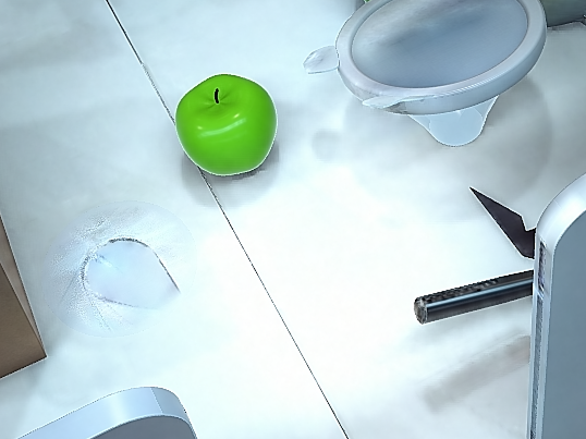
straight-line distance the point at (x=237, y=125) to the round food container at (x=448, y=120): 16.1 centimeters.
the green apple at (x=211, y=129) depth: 106.1 centimeters.
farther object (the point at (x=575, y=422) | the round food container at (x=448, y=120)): The round food container at (x=448, y=120).
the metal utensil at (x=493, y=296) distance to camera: 95.3 centimeters.
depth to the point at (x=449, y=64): 102.7 centimeters.
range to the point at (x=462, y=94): 99.6 centimeters.
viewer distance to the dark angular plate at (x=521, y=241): 104.8 centimeters.
